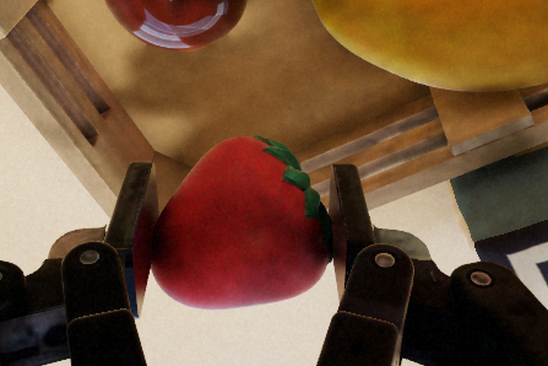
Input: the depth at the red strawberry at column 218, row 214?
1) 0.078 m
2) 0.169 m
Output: 2) 0.169 m
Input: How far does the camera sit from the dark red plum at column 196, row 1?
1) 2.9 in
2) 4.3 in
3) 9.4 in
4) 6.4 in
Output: 3) 9.4 in
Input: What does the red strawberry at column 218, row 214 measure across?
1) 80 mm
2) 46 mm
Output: 2) 46 mm
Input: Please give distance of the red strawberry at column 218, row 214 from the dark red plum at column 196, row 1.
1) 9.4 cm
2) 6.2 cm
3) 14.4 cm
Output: 1) 9.4 cm
